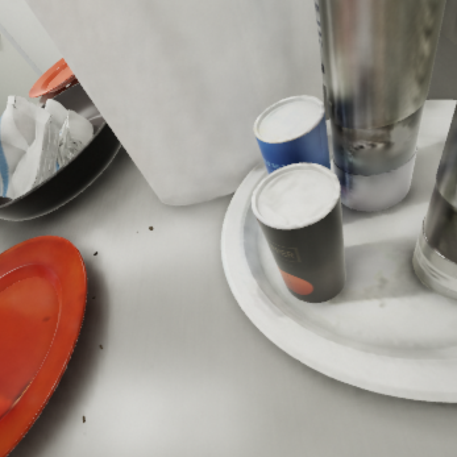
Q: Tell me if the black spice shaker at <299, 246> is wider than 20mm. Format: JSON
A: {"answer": true}
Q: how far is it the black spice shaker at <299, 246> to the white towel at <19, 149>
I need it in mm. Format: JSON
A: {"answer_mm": 434}
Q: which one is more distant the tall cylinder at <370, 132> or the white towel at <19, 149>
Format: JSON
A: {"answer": "white towel"}
